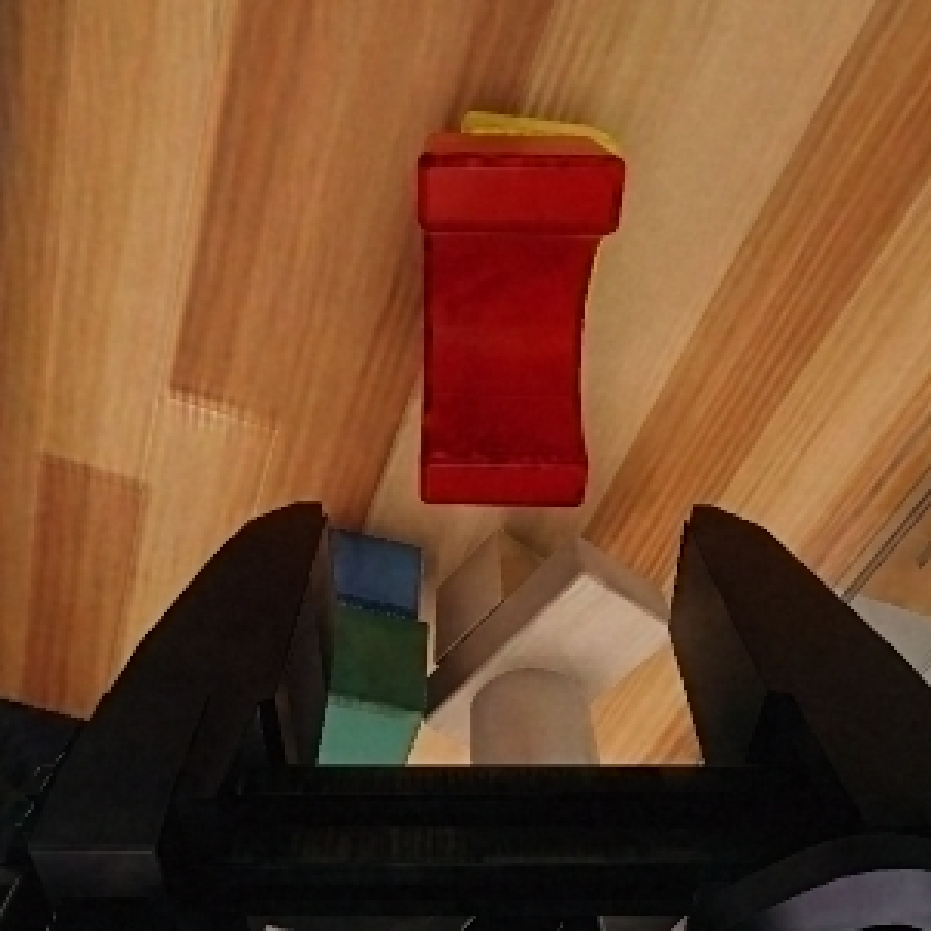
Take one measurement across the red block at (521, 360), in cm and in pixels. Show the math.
Real span ≈ 6.2 cm
Endpoints: (521, 133), (521, 507)
Apparent span = 507 - 133 = 374 px
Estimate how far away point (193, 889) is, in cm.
6.4
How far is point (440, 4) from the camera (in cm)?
13.8
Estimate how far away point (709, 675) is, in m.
0.088
